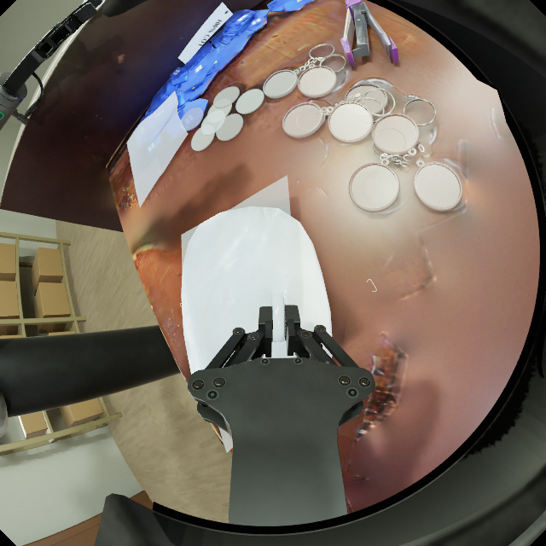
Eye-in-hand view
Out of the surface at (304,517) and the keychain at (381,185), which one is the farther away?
I think the keychain at (381,185).
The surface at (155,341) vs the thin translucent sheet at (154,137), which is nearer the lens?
The thin translucent sheet at (154,137) is closer to the camera.
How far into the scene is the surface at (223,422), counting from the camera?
114 mm, roughly.
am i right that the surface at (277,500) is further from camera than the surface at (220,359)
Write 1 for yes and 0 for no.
0
